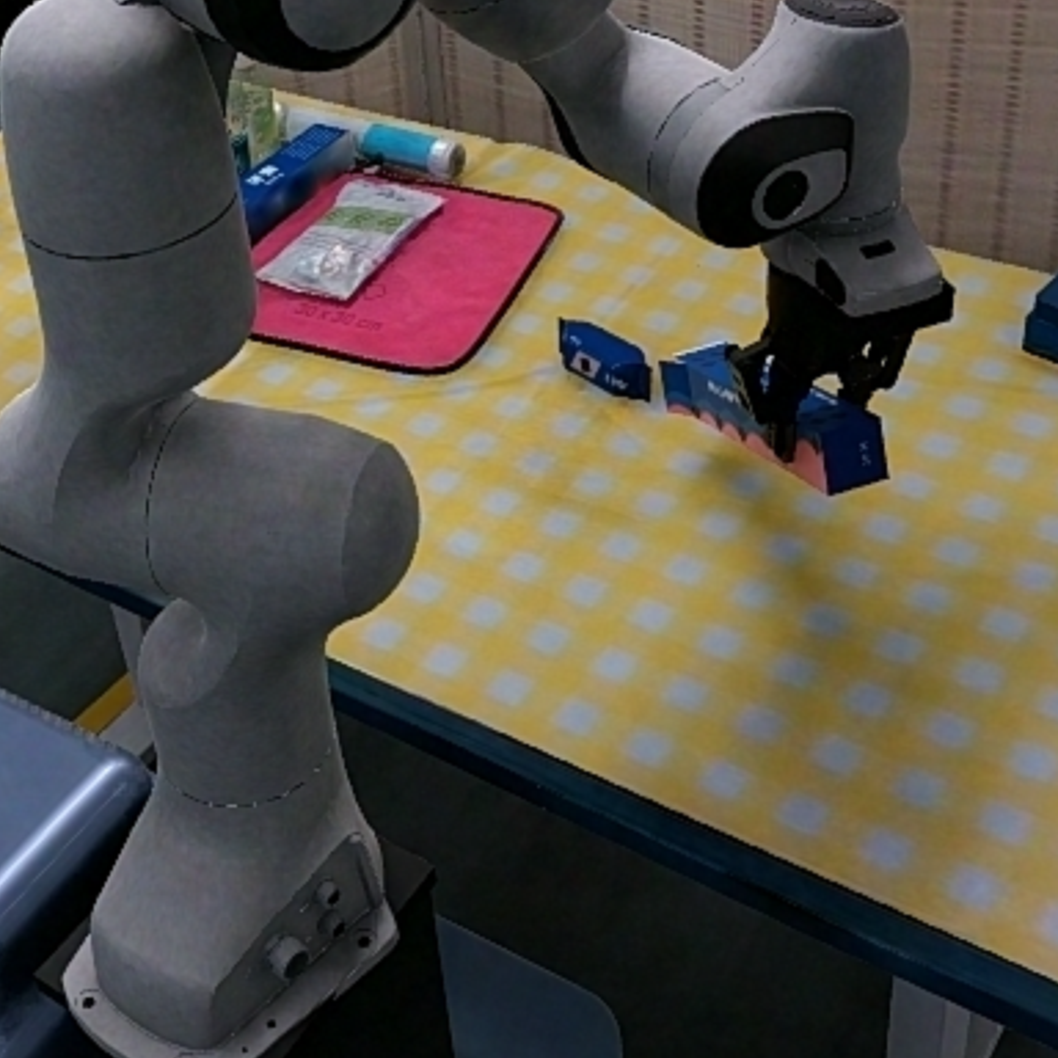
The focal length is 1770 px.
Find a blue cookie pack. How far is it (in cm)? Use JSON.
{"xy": [632, 373], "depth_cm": 152.4}
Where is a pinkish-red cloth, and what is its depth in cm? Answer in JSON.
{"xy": [442, 260], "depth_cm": 174.9}
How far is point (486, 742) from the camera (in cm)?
124.7
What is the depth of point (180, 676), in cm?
99.9
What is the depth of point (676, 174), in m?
1.050
